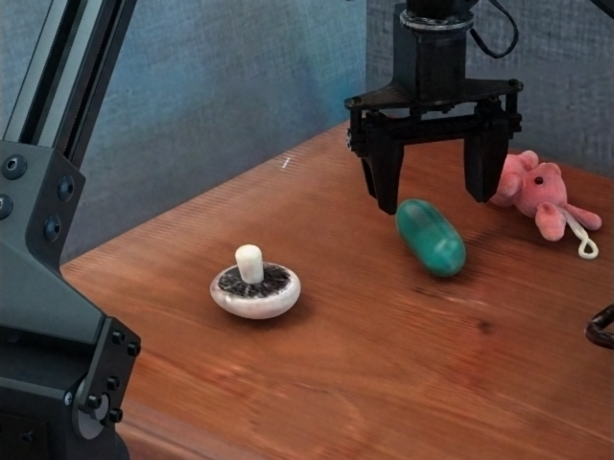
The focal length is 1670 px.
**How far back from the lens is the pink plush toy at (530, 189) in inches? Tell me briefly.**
The camera is 38.9 inches from the pink plush toy at (530, 189).

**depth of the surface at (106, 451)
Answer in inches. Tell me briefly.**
I'd say 20.6 inches.

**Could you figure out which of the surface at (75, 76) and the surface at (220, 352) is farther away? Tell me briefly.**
The surface at (220, 352) lies farther out.

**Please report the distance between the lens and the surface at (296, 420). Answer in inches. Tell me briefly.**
31.6 inches.

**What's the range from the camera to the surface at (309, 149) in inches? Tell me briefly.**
It's about 43.5 inches away.

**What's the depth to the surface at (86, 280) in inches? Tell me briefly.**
The camera is 36.9 inches from the surface at (86, 280).

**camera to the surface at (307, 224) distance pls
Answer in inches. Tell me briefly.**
Approximately 39.4 inches.

